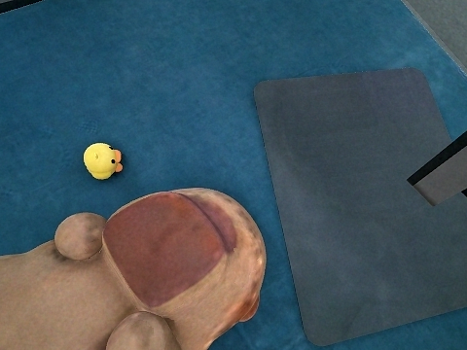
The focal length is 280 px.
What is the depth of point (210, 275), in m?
0.156
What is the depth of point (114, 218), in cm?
16.4
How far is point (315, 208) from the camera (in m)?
0.305
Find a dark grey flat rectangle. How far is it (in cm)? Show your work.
Location: (311, 127)
Endpoints: (347, 72), (409, 322)
Apparent size = √((409 - 347)² + (322 - 72)²) = 258 px
True size ≈ 29.4 cm
Distance from the camera = focal length × true size / apparent size = 280 × 29.4 / 258 = 31.9 cm
